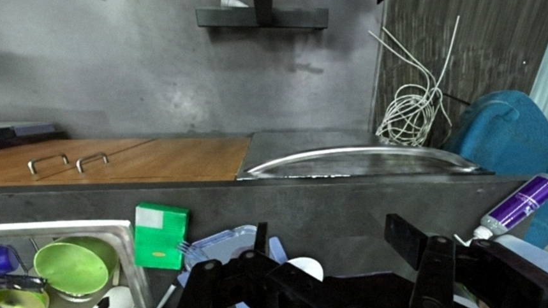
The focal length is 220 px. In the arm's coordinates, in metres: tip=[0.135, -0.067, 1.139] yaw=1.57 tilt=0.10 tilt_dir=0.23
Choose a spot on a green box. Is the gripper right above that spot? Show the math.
Green box: at (157, 251)
Spot straight below the gripper: (275, 117)
Error right in the image ≈ -0.264 m
Error up in the image ≈ -0.172 m
Image right, in the arm's axes = (cos(yaw), sin(yaw)) = (cos(1.57), sin(1.57)) = (0.001, 1.000)
Image up, in the arm's axes = (-sin(yaw), cos(yaw)) = (-1.000, 0.001)
Move = error right · image right + error up · image up = -0.264 · (0.001, 1.000) + (-0.172) · (-1.000, 0.001) = (0.172, -0.264) m
Goal = tip + move = (0.135, -0.067) + (0.172, -0.264) = (0.307, -0.331) m
Distance to move = √(0.172² + (-0.264)²) = 0.315 m
Lined up (within 0.02 m)? 0.315 ≥ 0.02, so no
